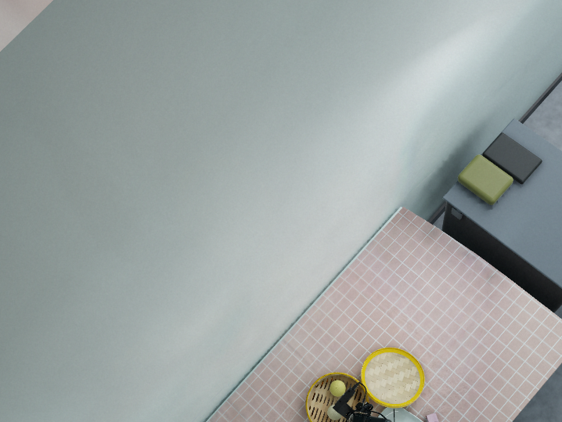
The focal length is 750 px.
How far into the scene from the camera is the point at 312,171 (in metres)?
1.933

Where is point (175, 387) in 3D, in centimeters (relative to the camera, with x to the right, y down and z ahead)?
(-31.3, 52.4, 221.0)

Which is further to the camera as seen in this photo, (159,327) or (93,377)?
(159,327)

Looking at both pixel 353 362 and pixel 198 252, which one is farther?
pixel 353 362

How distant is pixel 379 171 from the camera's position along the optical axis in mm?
2394

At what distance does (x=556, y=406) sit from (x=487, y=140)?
120.4cm

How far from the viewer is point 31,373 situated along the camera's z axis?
4.780 feet

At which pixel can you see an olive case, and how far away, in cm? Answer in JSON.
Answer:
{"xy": [475, 175], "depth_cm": 282.1}

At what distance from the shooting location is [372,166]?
2.299 meters

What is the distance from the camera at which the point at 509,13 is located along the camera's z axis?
2.372 meters

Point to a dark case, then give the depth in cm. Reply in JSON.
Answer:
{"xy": [503, 152], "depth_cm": 285.7}

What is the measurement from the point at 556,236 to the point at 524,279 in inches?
10.43

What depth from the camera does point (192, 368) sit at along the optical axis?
87.45 inches

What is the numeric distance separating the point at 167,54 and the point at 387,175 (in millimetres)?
1459

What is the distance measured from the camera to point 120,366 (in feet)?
5.845

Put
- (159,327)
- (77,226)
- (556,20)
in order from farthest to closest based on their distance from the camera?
(556,20)
(159,327)
(77,226)

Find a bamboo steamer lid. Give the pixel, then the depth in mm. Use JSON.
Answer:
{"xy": [390, 381], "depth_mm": 2623}

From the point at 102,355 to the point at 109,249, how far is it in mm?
380

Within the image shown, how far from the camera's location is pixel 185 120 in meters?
1.302

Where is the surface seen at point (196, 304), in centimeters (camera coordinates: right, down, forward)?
(-21.5, 23.8, 190.6)
